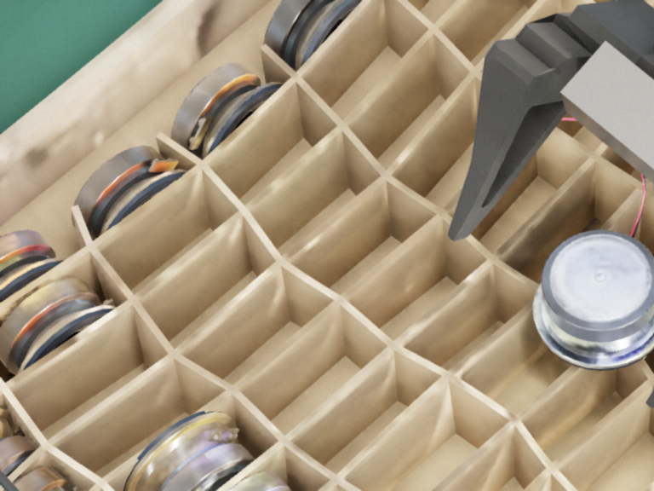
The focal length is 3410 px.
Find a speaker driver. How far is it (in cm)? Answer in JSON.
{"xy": [598, 293], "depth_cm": 128.5}
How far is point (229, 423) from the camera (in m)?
1.309
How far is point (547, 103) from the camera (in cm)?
120.9
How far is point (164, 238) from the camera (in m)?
1.369
